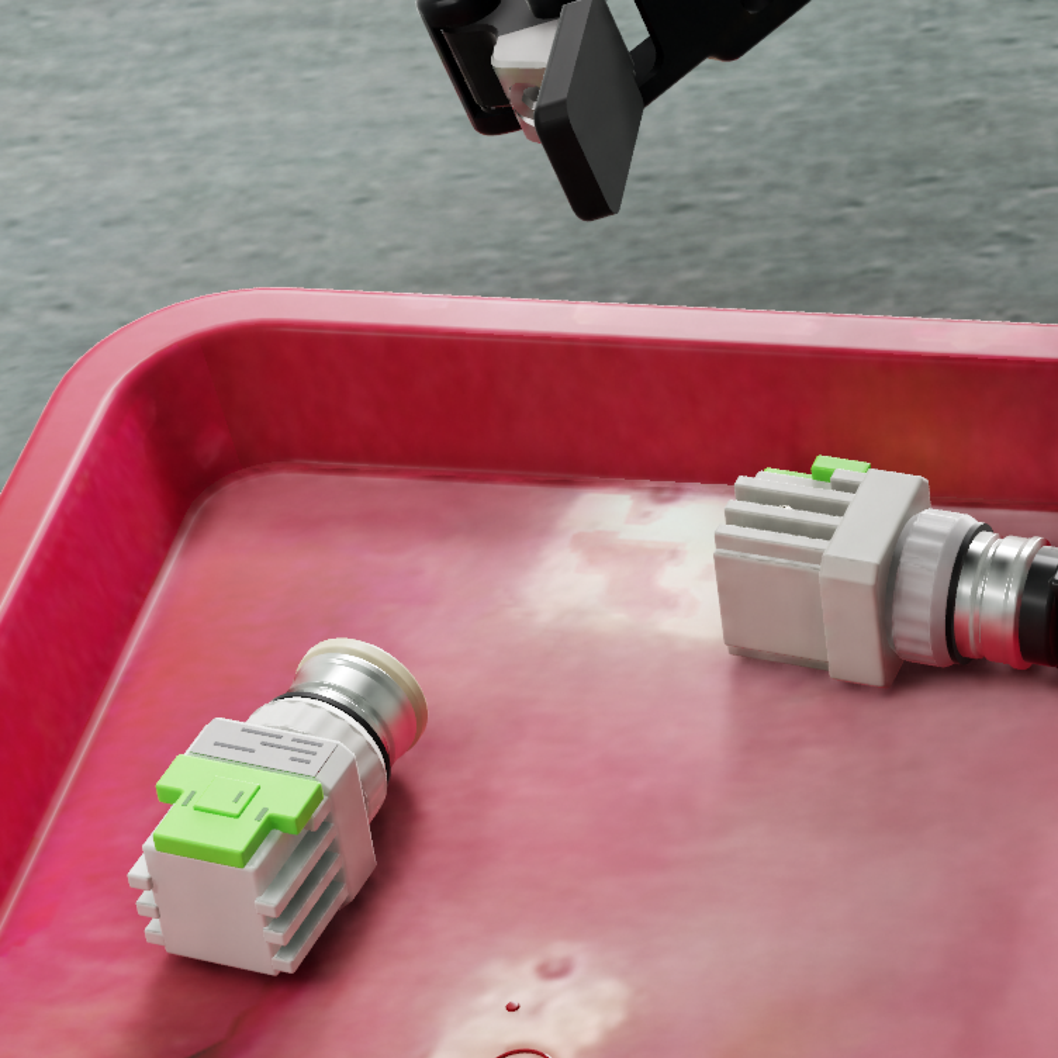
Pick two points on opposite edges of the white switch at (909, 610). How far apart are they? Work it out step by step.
Real span: about 3.4 cm
Edges: (891, 685), (934, 509)
Apparent span = sqrt((934 - 891)^2 + (685 - 509)^2) = 181 px
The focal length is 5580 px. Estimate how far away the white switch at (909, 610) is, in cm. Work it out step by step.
Depth = focal length * real span / apparent span = 5580 * 3.4 / 181 = 104.8 cm
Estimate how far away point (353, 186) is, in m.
1.171
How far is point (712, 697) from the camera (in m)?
1.027
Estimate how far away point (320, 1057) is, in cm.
96.3
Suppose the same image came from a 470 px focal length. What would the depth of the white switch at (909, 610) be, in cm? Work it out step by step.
Depth = focal length * real span / apparent span = 470 * 3.4 / 181 = 8.8 cm
